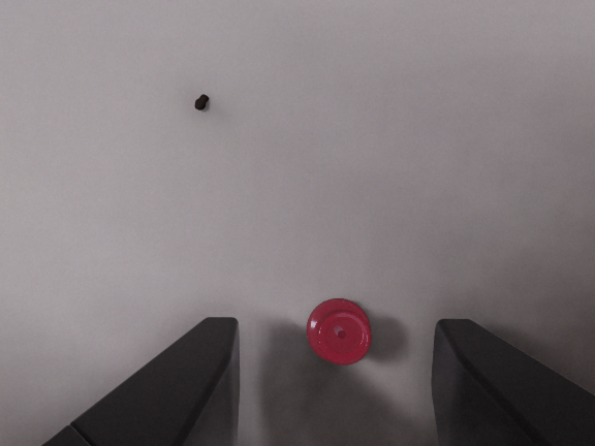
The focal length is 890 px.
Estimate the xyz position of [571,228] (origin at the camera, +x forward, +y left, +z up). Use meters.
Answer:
(0.125, -0.038, -0.001)

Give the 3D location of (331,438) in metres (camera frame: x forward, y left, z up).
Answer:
(0.124, -0.005, -0.030)

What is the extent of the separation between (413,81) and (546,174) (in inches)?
0.90

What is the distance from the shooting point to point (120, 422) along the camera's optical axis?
7.7 cm

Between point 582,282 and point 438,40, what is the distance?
3.9 centimetres

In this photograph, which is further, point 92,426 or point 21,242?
point 21,242

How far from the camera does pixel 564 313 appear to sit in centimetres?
12.5

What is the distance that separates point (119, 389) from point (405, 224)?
2.13 inches

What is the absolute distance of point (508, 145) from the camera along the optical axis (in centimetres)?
12.6

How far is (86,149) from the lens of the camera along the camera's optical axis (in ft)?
0.41

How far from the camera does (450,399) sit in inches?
3.92

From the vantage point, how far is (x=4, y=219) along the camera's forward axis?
0.414 ft

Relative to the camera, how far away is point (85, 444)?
2.88 inches

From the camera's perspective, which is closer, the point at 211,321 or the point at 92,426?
the point at 92,426

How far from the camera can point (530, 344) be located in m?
0.12

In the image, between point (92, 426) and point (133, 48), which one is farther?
point (133, 48)
